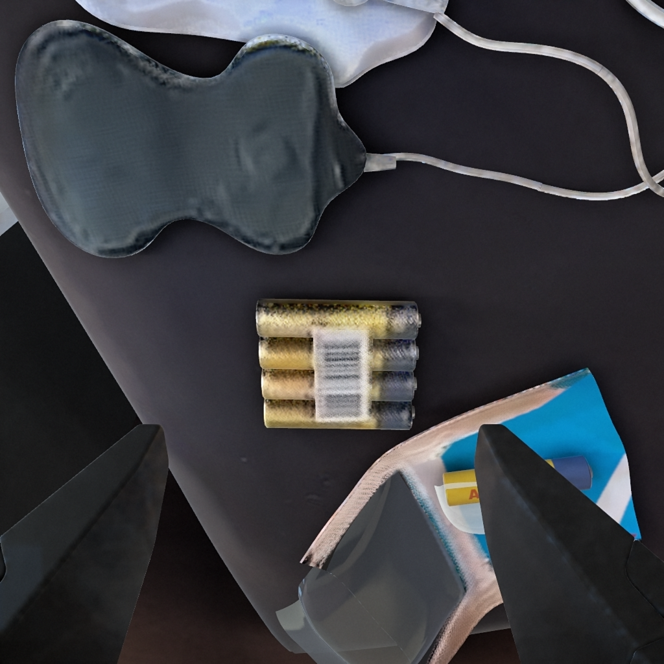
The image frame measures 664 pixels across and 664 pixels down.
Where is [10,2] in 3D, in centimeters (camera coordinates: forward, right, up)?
(13.8, -7.0, 7.2)

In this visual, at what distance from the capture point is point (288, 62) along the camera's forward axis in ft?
0.448

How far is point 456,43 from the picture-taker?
14.1 cm

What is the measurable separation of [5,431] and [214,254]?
0.218 meters

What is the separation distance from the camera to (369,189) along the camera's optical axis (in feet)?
0.517

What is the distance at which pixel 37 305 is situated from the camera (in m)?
0.388

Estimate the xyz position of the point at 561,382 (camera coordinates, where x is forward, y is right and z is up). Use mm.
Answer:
(180, 65, -14)

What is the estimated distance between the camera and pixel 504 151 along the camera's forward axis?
0.153 m

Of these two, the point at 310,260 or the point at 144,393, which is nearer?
the point at 310,260

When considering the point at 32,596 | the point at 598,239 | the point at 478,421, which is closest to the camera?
the point at 32,596

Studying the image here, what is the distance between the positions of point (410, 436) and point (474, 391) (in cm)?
2.5

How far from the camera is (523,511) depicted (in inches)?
3.61

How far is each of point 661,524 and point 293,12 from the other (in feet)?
0.654

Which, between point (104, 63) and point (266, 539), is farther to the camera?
point (266, 539)

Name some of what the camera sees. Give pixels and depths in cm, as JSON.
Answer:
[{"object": "electrode accessory", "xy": [380, 163], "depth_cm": 14.9}]

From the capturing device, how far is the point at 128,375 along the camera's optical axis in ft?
0.666

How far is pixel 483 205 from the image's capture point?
160 millimetres

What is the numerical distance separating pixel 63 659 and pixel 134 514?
0.023m
